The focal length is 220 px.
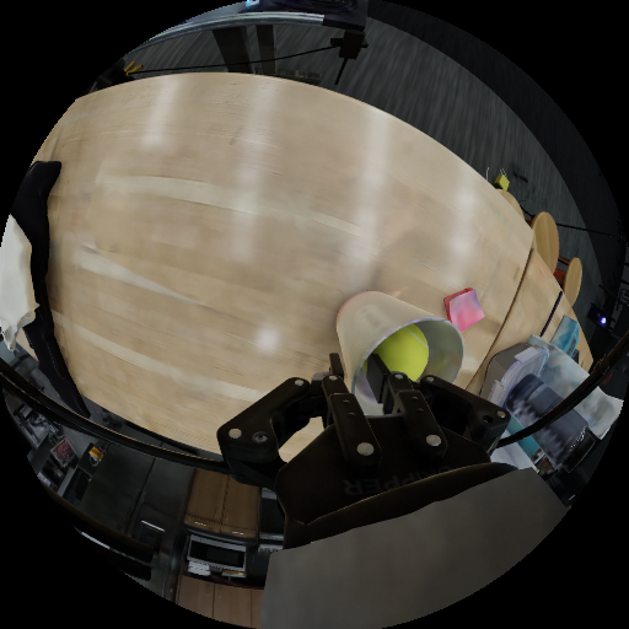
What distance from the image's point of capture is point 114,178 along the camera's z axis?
0.527 ft

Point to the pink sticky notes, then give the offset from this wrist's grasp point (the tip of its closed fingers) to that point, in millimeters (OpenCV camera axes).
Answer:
(467, 308), offset (193, -46, 105)

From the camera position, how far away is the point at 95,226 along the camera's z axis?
0.178 meters

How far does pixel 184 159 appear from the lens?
0.173 m

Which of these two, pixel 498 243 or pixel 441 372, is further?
pixel 498 243

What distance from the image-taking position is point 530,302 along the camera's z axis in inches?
11.45

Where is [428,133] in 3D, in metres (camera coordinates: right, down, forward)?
(0.730, -1.163, 0.949)

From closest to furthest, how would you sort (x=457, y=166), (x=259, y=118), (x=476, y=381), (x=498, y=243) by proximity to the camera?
(x=259, y=118)
(x=457, y=166)
(x=498, y=243)
(x=476, y=381)

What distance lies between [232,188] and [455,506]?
10.23 inches

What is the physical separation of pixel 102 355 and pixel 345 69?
69.85 inches

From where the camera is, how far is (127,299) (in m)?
0.222

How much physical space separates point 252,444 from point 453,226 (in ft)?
0.992

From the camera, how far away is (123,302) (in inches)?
8.80

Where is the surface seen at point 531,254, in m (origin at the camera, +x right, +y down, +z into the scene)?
(0.397, -0.109, 0.255)

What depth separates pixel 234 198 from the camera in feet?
0.653

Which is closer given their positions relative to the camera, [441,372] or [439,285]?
[441,372]

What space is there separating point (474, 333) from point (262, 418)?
35.5 centimetres

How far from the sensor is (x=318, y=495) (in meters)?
0.049
